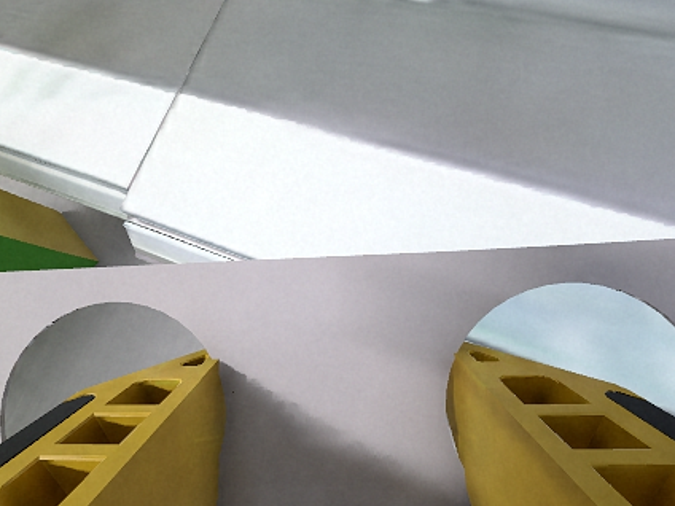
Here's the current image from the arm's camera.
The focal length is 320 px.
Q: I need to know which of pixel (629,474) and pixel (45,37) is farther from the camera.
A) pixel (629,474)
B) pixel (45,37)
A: B) pixel (45,37)
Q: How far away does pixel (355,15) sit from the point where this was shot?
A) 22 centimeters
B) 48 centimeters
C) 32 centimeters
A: A) 22 centimeters
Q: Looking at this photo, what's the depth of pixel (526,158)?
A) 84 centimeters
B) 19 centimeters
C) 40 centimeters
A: B) 19 centimeters
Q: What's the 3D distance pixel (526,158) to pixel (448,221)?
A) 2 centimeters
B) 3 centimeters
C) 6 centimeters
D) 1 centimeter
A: C) 6 centimeters
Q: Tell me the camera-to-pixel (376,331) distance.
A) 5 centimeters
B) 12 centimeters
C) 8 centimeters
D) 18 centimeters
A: C) 8 centimeters
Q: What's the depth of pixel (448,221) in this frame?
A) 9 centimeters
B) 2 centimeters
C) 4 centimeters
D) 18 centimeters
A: D) 18 centimeters
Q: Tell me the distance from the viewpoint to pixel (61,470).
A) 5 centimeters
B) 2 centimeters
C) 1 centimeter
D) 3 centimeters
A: A) 5 centimeters
